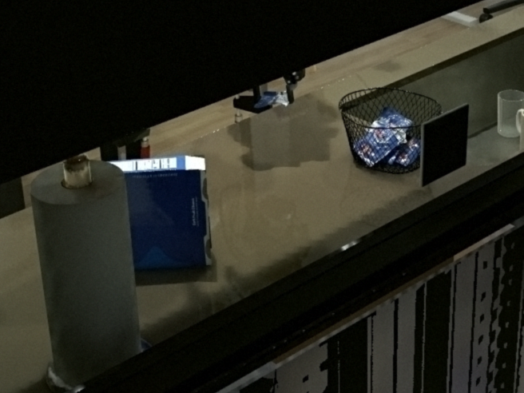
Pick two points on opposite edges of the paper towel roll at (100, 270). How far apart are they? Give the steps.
Real size: about 12.5 cm
Opposite edges: (41, 278), (133, 266)
Size in the image = sqrt((133 - 41)^2 + (278 - 266)^2) = 93 px
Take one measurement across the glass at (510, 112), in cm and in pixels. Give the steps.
Real size: about 11.4 cm
Opposite edges: (510, 90), (510, 137)
Size in the image = 137 - 90 = 47 px
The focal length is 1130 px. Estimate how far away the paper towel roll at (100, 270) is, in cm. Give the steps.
Distance = focal length * real size / size in the image = 1130 * 12.5 / 93 = 151.9 cm
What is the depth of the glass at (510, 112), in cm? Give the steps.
Distance = focal length * real size / size in the image = 1130 * 11.4 / 47 = 274.1 cm
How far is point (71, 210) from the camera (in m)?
1.45
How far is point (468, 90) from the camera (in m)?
2.72
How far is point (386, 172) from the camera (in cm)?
212.5
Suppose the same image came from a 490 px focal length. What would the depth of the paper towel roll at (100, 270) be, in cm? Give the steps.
Distance = focal length * real size / size in the image = 490 * 12.5 / 93 = 65.9 cm
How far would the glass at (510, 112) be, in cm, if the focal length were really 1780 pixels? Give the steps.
Distance = focal length * real size / size in the image = 1780 * 11.4 / 47 = 431.7 cm
